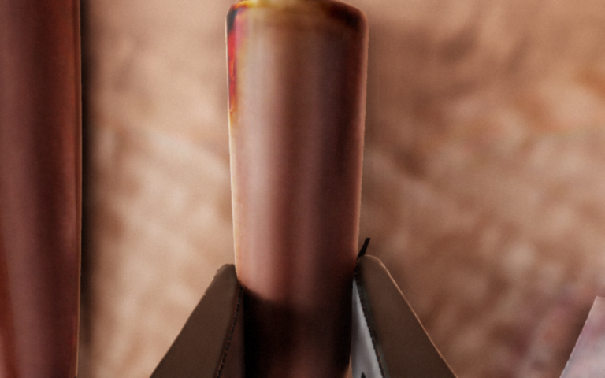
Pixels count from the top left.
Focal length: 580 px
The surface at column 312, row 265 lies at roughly 9 cm from the camera.
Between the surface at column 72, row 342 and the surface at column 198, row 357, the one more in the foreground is the surface at column 198, row 357.
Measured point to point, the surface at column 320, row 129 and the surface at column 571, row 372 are 6 cm apart.
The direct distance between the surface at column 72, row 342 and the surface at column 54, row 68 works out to 6 cm.
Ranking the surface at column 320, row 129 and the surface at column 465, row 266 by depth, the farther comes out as the surface at column 465, row 266.
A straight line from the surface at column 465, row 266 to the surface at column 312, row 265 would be 3 cm long.
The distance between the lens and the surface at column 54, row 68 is 11 cm.
